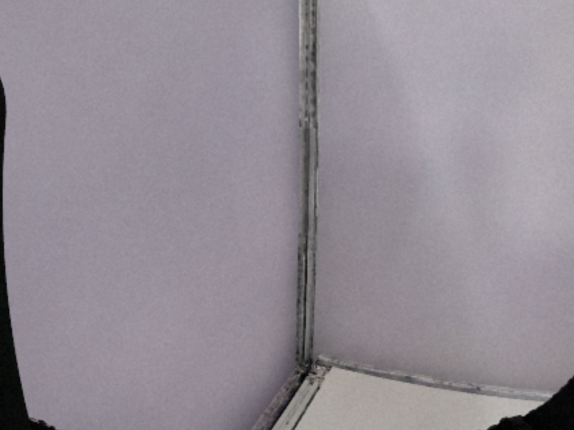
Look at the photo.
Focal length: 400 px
how much further is the surface at (x=393, y=285) than the surface at (x=228, y=276) from the cam
In centimeters, please. Answer in a sentence.
Answer: Compared with the surface at (x=228, y=276), the surface at (x=393, y=285) is farther from the lens by 19.0 centimeters.
Find the depth of the surface at (x=370, y=311). In centimeters, please. Answer in a sentence.
Answer: The camera is separated from the surface at (x=370, y=311) by 73.4 centimeters.
What is the distance between the camera and the surface at (x=188, y=39), in centimeters? Answer in a sentence.
Answer: Along the camera's viewing axis, the surface at (x=188, y=39) is 37.0 centimeters out.
